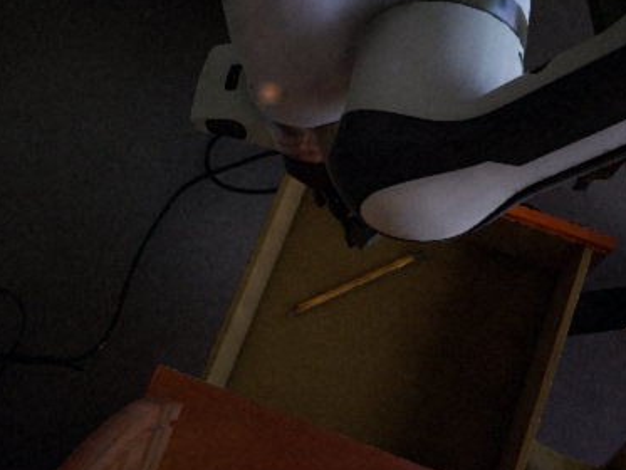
> Where along the depth axis is the point at column 448, row 360, counting from the camera in cm? Number only.
100.1
> If you measured straight from the point at column 448, row 360 to the point at column 435, row 52 with a ruler, what would you get in cm? Number only.
59.0
> The point at column 435, row 52: how much farther than the point at column 554, row 83 in cm? Number only.
6.5
> Is it more than 44 cm from the camera to the point at column 504, row 370?
yep
> Let me know the depth of the point at column 86, row 294. (in cm) Number only.
166.3
> From where this photo was taken, how far away is the point at column 401, row 148 in cm? Number only.
44.6
> What's the distance to the point at column 165, row 4 from the camera position in cm? Number only.
183.1
